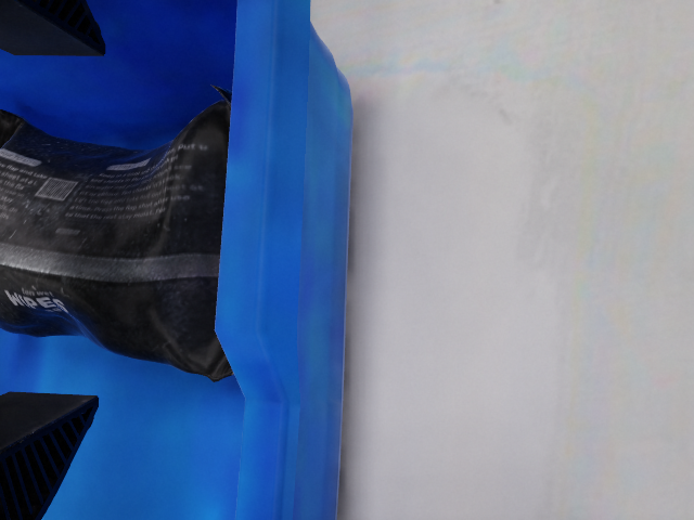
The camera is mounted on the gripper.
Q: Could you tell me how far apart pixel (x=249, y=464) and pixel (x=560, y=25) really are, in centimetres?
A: 14.3 cm
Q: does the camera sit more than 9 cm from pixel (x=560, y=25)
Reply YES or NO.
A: YES
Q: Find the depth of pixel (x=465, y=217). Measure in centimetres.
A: 18.1 cm
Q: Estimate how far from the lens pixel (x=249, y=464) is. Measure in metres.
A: 0.118 m
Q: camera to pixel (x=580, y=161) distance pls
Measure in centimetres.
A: 16.8 cm
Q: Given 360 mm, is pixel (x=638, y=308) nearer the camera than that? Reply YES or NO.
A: YES
